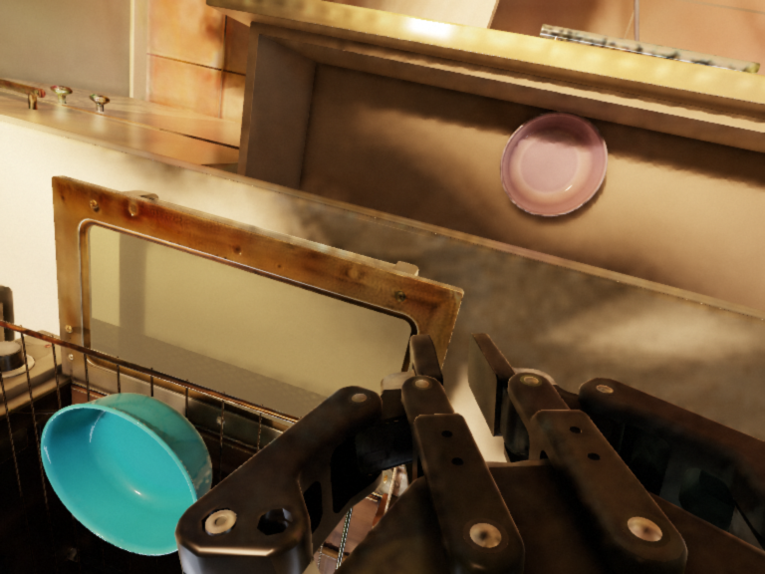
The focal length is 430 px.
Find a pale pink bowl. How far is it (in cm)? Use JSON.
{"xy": [542, 174], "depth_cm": 53.3}
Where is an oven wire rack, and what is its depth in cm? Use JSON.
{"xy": [262, 409], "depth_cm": 26.9}
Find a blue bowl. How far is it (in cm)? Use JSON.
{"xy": [143, 493], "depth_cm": 31.8}
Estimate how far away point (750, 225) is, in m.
0.50
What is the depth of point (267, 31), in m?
0.42
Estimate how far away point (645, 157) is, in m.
0.51
